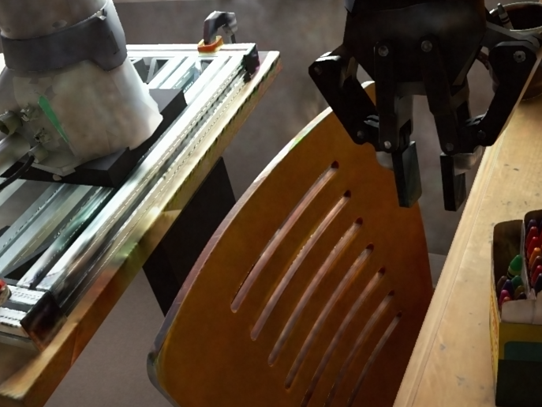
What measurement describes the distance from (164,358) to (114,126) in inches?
11.41

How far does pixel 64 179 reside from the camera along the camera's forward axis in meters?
0.69

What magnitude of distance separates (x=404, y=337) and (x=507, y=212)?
0.927ft

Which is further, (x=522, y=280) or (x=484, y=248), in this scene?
(x=484, y=248)

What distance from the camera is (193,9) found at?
129.2cm

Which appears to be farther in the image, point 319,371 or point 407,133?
point 319,371

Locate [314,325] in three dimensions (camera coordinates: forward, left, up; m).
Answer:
(0.668, -0.046, -0.130)

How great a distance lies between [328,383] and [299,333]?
0.08m

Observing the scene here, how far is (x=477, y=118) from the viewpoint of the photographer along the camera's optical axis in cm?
35.8

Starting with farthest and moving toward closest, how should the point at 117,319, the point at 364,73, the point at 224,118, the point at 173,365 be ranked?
the point at 117,319, the point at 364,73, the point at 224,118, the point at 173,365

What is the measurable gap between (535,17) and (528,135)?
0.15 meters

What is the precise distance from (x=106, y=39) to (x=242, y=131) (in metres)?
0.82

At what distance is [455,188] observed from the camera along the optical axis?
1.223ft

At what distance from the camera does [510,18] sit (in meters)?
0.71

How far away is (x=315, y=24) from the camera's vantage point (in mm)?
1194

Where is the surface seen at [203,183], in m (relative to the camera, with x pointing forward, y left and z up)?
(0.822, 0.088, 0.026)

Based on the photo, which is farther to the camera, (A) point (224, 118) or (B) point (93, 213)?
(A) point (224, 118)

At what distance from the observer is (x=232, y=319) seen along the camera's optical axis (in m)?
0.55

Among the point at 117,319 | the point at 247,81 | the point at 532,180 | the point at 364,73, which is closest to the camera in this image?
the point at 532,180

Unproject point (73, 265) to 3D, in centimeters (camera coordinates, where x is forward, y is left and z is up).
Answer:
(58.3, 18.3, -5.8)

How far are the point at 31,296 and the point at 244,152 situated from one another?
0.97 m

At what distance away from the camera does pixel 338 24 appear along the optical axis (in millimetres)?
1173

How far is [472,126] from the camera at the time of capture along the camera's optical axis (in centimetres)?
35.0
